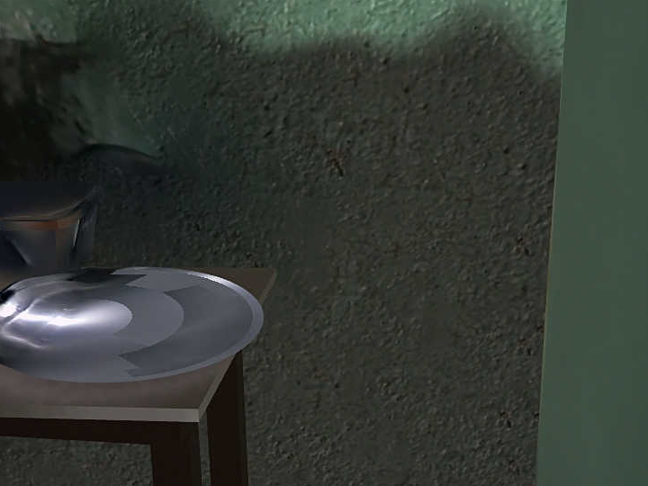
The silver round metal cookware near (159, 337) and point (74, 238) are 22.6 cm apart.
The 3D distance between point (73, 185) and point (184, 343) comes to 26.3 cm.
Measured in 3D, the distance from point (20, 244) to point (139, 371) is 29.1 cm.
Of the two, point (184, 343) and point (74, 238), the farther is point (74, 238).
